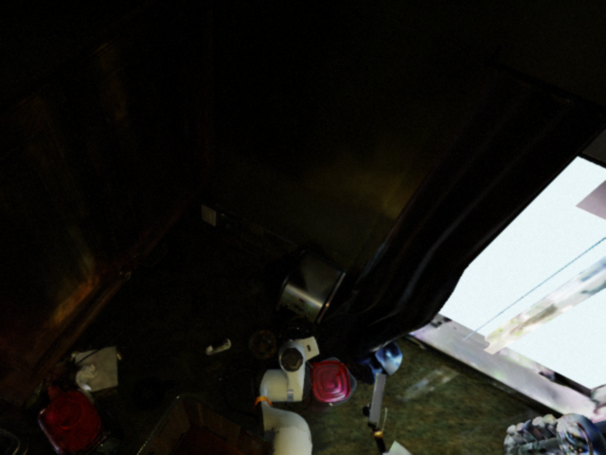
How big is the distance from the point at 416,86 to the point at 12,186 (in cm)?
87.0

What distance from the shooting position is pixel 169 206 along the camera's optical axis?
1359mm

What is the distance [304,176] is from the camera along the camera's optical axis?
144.2cm

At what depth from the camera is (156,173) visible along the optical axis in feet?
3.911

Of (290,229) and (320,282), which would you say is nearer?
(320,282)

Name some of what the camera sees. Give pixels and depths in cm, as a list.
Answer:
- dark brown panel (160, 64): 97.9 cm

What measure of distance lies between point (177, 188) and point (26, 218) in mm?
570

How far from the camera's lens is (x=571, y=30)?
80.9cm

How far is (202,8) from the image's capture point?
1.061m

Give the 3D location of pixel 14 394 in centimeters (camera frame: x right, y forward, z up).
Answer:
(-69.9, 103.8, -40.5)

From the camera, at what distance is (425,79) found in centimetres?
100.5

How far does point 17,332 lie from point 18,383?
0.180m

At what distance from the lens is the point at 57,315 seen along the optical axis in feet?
3.461

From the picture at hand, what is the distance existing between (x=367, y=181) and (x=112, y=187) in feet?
2.384

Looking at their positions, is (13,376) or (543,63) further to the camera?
(13,376)

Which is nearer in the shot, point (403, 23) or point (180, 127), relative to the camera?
point (403, 23)

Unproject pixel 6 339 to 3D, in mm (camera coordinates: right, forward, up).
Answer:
(-643, 926, -243)

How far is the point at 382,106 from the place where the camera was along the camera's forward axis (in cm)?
111.1
